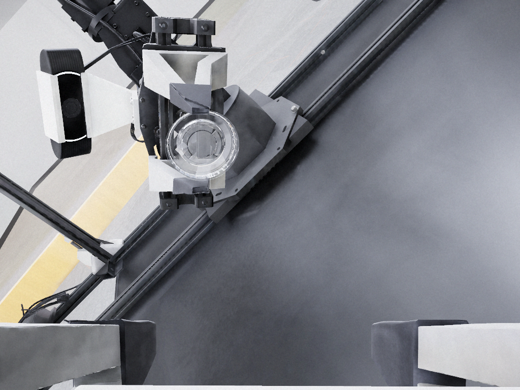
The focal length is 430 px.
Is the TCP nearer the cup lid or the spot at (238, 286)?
the cup lid
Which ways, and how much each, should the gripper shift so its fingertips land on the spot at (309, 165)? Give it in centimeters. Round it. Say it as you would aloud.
right: six centimetres, up: five centimetres, forward: forty-three centimetres
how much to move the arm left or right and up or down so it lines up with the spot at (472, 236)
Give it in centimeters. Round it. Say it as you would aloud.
right: fifteen centimetres, up: zero centimetres
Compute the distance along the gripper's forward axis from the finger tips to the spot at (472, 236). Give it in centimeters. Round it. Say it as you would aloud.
nineteen centimetres
